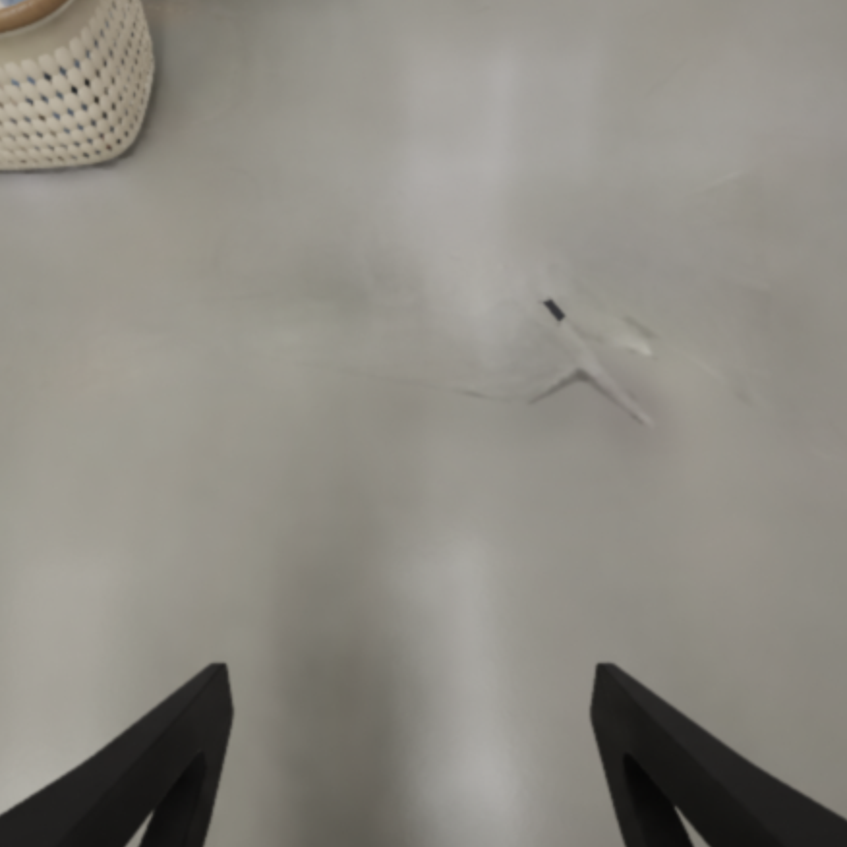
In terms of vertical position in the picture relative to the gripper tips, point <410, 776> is further down.
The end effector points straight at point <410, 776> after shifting 0.3 inches right and 9.3 inches down.
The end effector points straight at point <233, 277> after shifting 6.1 inches left and 2.3 inches up.
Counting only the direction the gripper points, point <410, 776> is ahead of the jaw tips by 6.3 inches.
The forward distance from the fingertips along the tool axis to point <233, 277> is 16.0 inches.
